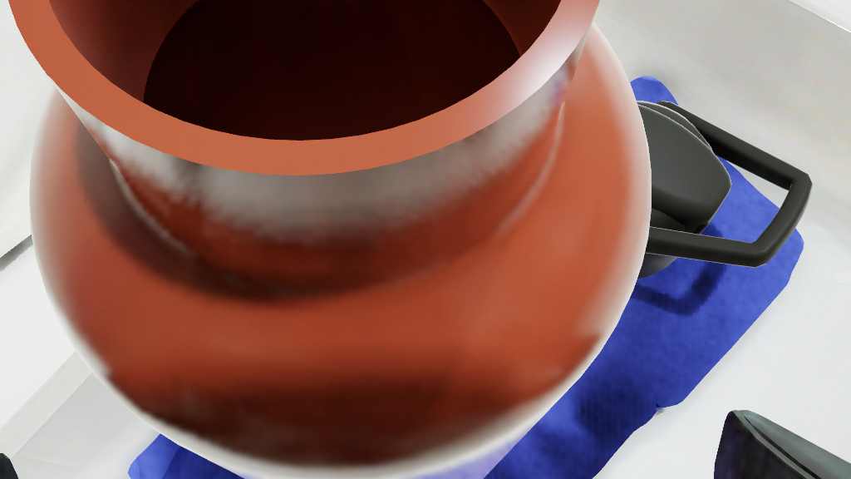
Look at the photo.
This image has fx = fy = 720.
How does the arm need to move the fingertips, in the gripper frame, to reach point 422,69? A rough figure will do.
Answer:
right 0 inches, up 2 inches, forward 2 inches
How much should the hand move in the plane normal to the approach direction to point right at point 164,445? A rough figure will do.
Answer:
left 3 inches, down 3 inches
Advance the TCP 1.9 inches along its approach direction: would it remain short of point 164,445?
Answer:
yes
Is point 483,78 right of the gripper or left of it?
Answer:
right
